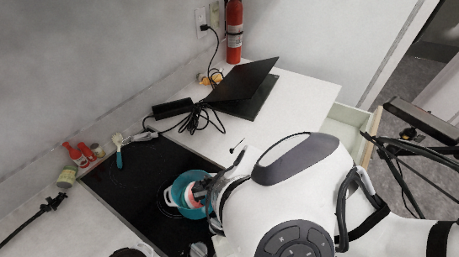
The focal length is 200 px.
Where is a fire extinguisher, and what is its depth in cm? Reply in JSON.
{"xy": [235, 38], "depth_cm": 97.8}
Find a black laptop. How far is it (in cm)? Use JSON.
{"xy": [252, 86], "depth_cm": 76.4}
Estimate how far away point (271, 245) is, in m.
0.158
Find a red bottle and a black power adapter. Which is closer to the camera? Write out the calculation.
Red bottle: at (79, 156), depth ~ 61.8 cm
Black power adapter: at (173, 109), depth ~ 79.8 cm
Depths: 61.8 < 79.8
Closer: red bottle
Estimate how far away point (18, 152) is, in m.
0.526
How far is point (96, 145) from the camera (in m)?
0.654
